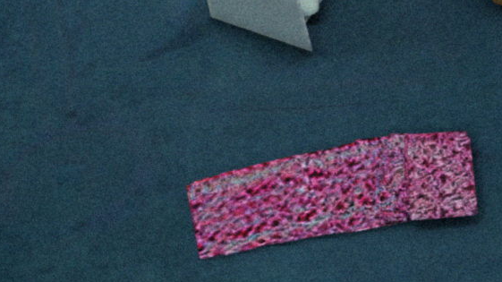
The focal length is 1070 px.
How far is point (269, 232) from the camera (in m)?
0.947
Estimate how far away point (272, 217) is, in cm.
95.6
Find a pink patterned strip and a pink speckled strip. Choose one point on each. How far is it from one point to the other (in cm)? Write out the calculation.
Pink patterned strip: pixel (343, 192), depth: about 95.9 cm
Pink speckled strip: pixel (293, 195), depth: about 96.7 cm
Difference in the image plane: about 4.4 cm
Depth difference = 96.7 - 95.9 = 0.8 cm
Straight-line distance = sqrt(difference in the image plane^2 + depth difference^2) = sqrt(4.4^2 + 0.8^2) = 4.5 cm
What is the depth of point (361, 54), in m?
1.062
